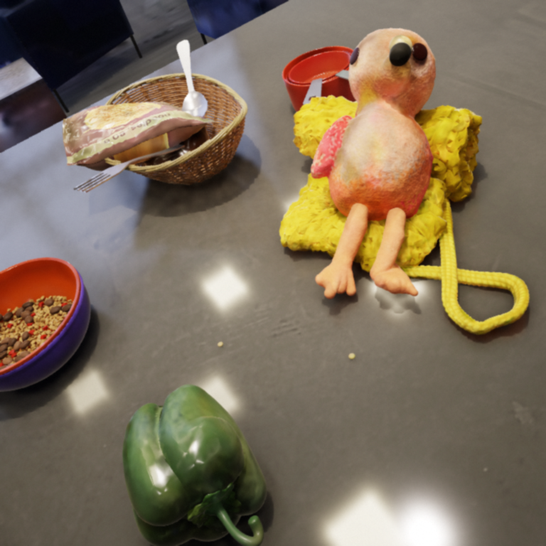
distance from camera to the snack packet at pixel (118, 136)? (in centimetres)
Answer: The camera is 58.1 cm from the snack packet at pixel (118, 136).
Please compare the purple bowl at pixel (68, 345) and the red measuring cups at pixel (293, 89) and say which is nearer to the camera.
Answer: The purple bowl is nearer the lens.
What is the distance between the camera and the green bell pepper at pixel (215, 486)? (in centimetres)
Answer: 29.1 cm from the camera.
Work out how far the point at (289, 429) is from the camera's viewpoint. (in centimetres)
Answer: The point at (289, 429) sits about 36.9 cm away.
